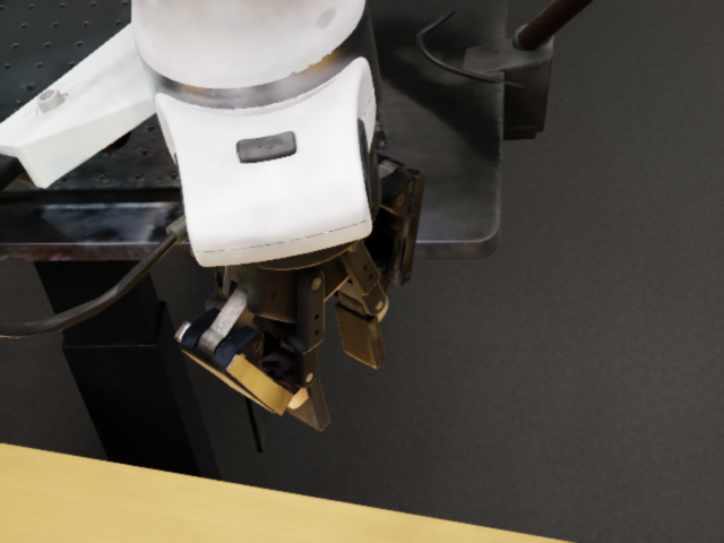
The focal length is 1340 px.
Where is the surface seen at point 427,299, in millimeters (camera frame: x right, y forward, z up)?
(94, 1937, -40)

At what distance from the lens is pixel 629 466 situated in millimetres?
1711

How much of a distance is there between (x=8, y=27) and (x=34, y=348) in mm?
965

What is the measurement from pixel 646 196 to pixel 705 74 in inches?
12.01

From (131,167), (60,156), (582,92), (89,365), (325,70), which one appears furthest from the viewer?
(582,92)

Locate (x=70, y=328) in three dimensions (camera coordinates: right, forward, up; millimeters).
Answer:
(-234, 1078, -46)

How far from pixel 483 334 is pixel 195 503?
1.076 m

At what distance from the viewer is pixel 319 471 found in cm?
175.4

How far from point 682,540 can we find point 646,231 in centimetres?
52.3

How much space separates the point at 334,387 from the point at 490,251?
99.5 centimetres

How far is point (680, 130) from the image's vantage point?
2.121 m

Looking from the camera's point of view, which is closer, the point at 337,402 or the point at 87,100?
the point at 87,100

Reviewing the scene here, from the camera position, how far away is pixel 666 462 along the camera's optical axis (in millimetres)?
1710

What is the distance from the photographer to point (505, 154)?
6.972 ft

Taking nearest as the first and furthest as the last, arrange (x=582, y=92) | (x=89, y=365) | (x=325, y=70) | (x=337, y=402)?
(x=325, y=70) < (x=89, y=365) < (x=337, y=402) < (x=582, y=92)

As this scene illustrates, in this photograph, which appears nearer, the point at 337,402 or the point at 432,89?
the point at 432,89

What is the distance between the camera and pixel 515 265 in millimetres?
1964

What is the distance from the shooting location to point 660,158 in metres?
2.083

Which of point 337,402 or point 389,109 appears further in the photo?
point 337,402

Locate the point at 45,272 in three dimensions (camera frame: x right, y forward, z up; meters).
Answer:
(-0.243, 1.028, 0.000)

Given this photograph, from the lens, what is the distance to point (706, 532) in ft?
5.370

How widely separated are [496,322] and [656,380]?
239 mm

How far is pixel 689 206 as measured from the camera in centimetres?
200.8
